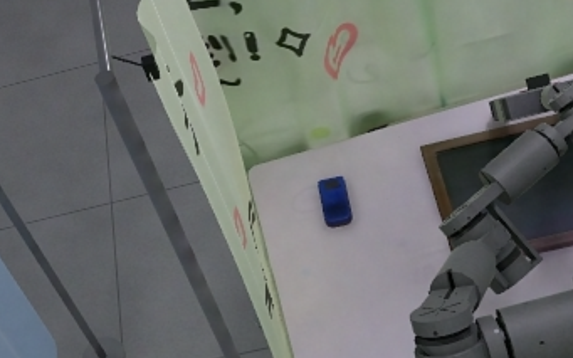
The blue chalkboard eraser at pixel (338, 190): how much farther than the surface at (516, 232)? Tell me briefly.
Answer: Roughly 0.47 m farther from the camera.
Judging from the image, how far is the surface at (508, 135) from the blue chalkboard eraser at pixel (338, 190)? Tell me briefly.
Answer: Looks like 0.36 m.
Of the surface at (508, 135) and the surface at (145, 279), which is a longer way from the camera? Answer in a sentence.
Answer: The surface at (145, 279) sits farther back.
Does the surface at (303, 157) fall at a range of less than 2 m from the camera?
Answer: no
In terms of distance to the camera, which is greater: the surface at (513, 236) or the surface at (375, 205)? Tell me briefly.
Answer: Probably the surface at (375, 205).
